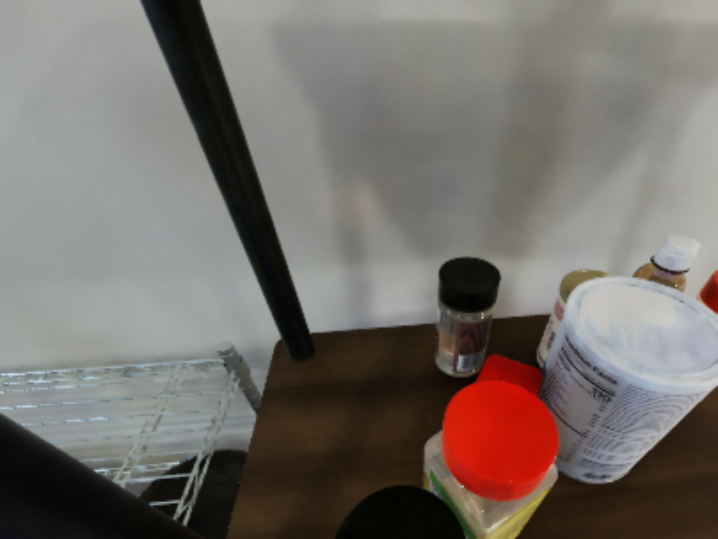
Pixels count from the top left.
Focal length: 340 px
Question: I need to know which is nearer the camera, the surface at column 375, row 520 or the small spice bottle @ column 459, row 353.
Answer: The surface at column 375, row 520.

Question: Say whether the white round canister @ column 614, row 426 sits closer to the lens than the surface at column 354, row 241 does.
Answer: Yes.

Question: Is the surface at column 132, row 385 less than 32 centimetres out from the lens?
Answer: No.

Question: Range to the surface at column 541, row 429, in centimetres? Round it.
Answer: About 13 centimetres.

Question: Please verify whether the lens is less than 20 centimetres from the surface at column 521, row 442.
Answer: Yes.

